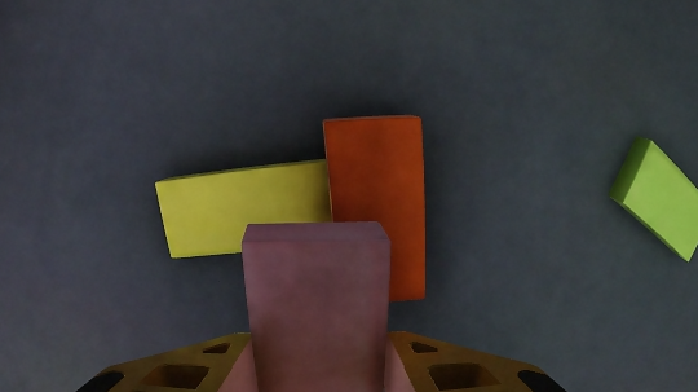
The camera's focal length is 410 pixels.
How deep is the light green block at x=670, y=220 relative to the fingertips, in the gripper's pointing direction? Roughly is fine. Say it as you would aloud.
Five centimetres
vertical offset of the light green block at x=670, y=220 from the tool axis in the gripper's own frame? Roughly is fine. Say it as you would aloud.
Up: one centimetre
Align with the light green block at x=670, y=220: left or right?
Right
